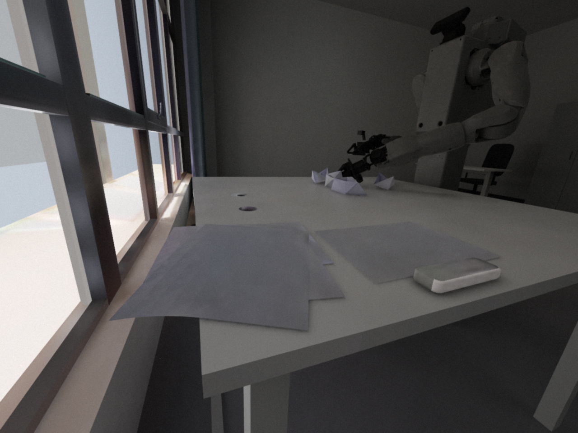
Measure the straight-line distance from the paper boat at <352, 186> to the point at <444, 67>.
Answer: approx. 86.1 cm
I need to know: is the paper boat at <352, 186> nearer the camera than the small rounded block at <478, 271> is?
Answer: no
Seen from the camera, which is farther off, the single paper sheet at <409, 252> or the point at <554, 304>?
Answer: the point at <554, 304>
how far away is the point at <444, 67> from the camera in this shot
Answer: approx. 119.0 cm
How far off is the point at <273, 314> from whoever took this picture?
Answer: approx. 25.3 cm
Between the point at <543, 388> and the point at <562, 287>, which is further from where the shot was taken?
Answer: the point at <543, 388>
